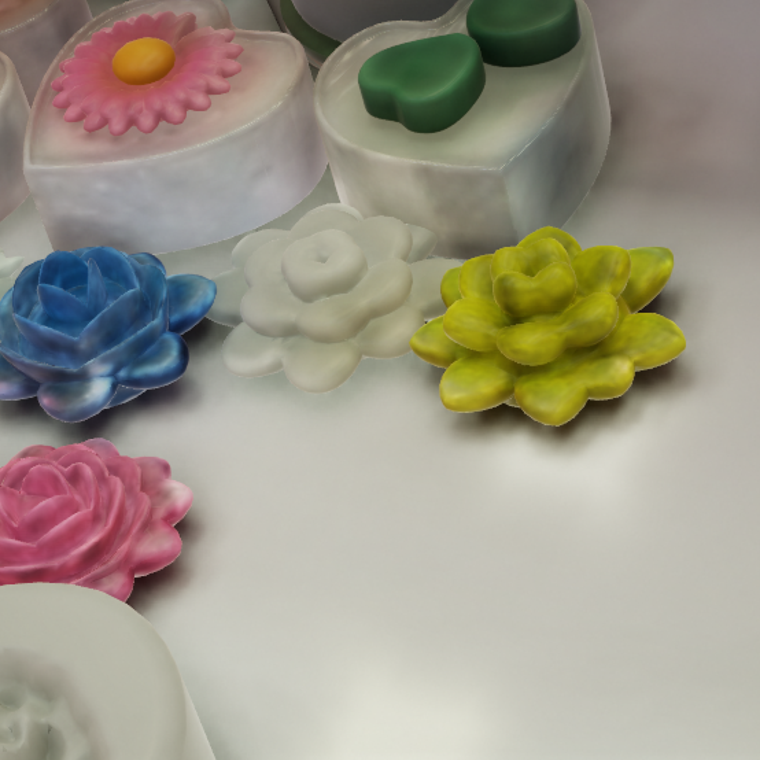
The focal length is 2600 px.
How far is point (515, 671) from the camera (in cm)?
31.7
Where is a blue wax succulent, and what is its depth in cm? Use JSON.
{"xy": [129, 309], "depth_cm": 36.2}
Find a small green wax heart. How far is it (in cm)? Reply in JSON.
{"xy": [454, 73], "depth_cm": 36.8}
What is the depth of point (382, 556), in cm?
33.6
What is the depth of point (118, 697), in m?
0.29
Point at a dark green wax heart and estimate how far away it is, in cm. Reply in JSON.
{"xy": [543, 26], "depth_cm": 37.2}
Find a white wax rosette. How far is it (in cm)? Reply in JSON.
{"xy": [297, 318], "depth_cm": 36.0}
